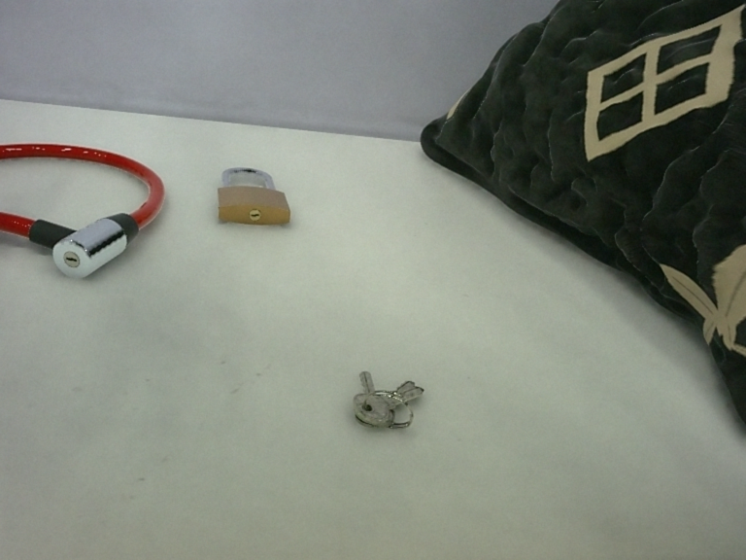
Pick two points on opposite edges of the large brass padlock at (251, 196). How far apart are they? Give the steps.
True size ≈ 5.8 cm
Opposite edges: (216, 196), (285, 196)
Size in pixels = 285 − 216 = 69 px
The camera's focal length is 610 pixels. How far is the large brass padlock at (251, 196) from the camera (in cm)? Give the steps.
Distance from the camera = focal length × true size / size in pixels = 610 × 5.8 / 69 = 51.3 cm
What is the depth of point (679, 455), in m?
0.314
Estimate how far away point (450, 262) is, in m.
0.492
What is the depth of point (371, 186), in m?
0.638
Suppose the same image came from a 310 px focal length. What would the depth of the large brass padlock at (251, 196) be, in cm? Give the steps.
Distance from the camera = focal length × true size / size in pixels = 310 × 5.8 / 69 = 26.1 cm
